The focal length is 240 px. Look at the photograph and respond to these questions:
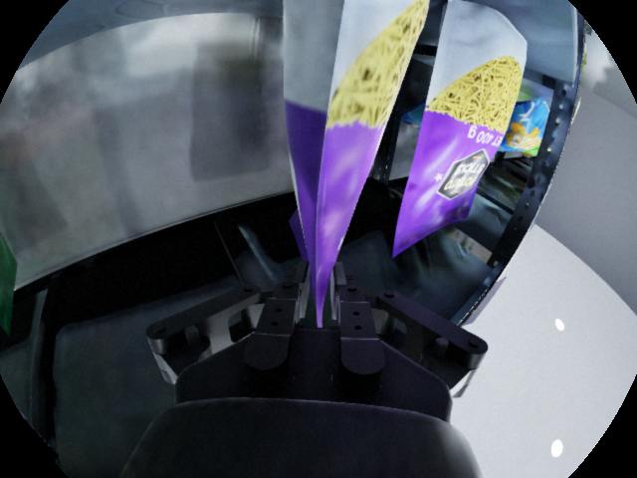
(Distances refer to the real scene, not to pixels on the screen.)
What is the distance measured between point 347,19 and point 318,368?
111mm

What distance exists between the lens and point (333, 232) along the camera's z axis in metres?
0.113

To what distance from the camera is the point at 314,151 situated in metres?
0.087

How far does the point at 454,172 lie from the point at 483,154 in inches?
1.99

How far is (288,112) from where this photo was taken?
0.303ft

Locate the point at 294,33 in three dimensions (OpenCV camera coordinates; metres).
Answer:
(-0.009, -0.080, 0.068)

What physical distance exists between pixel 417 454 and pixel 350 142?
93 millimetres

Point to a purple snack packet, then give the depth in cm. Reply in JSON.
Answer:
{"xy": [469, 43], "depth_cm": 13.1}

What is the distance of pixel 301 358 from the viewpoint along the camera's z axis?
0.224ft

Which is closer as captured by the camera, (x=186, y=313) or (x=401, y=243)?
(x=186, y=313)

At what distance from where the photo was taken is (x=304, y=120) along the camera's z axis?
84 mm

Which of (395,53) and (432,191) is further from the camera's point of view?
(432,191)

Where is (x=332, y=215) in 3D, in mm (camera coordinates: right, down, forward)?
(6, -10, 105)

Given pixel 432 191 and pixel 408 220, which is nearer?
pixel 432 191

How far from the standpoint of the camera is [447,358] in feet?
0.238

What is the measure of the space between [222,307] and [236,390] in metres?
0.045

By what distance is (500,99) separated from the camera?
0.154m

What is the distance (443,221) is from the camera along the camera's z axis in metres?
0.318
